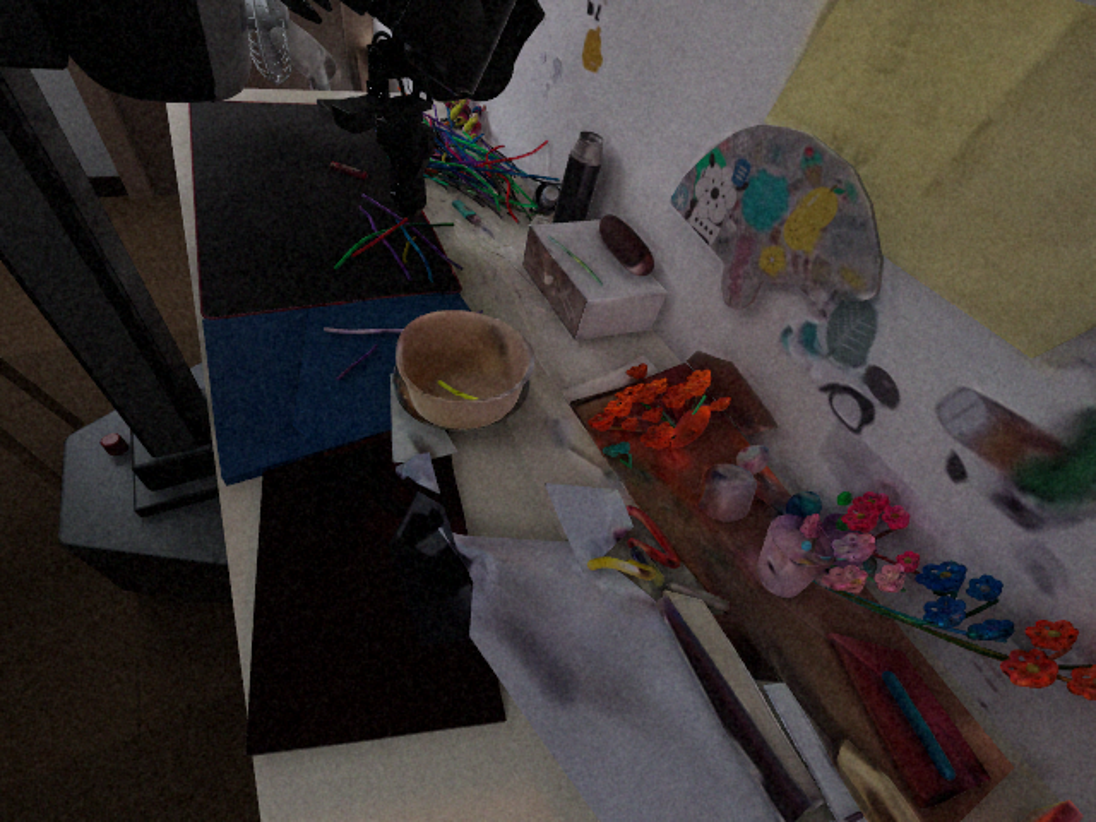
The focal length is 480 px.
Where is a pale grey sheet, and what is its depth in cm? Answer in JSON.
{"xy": [643, 738], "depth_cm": 45.5}
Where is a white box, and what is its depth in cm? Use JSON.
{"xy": [593, 312], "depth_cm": 79.9}
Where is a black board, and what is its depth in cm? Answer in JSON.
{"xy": [317, 603], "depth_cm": 48.7}
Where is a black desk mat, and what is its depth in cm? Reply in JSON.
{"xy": [266, 262], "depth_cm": 80.6}
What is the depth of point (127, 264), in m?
0.74
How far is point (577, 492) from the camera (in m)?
0.62
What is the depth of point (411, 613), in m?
0.49
